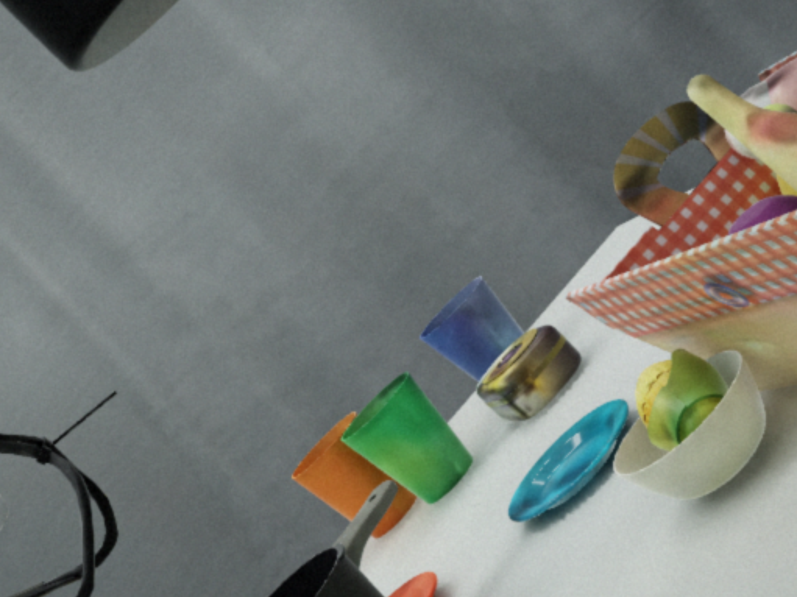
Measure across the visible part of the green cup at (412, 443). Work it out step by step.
Real span ≈ 6.1 cm
Edges: (384, 472), (441, 415)
Apparent span = √((441 − 384)² + (472 − 415)²) = 81 px
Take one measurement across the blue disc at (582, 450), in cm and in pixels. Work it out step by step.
Real span ≈ 9.7 cm
Edges: (513, 520), (628, 405)
Apparent span = √((628 − 513)² + (520 − 405)²) = 163 px
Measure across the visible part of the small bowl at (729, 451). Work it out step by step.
Real span ≈ 7.1 cm
Edges: (639, 487), (756, 386)
Apparent span = √((756 − 639)² + (487 − 386)²) = 155 px
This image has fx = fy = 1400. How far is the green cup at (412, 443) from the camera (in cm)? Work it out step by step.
Depth = focal length × real span ÷ apparent span = 1400 × 6.1 ÷ 81 = 105.4 cm
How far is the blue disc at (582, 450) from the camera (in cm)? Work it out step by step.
Depth = focal length × real span ÷ apparent span = 1400 × 9.7 ÷ 163 = 83.3 cm
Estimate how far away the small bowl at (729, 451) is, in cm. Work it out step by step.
Depth = focal length × real span ÷ apparent span = 1400 × 7.1 ÷ 155 = 64.1 cm
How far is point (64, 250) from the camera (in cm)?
149.6
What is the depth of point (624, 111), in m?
1.75
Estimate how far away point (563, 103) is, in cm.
173.0
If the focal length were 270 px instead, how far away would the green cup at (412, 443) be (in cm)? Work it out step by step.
Depth = focal length × real span ÷ apparent span = 270 × 6.1 ÷ 81 = 20.3 cm
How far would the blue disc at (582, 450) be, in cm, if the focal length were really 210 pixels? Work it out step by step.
Depth = focal length × real span ÷ apparent span = 210 × 9.7 ÷ 163 = 12.5 cm
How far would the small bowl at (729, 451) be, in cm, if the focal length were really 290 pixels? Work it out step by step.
Depth = focal length × real span ÷ apparent span = 290 × 7.1 ÷ 155 = 13.3 cm
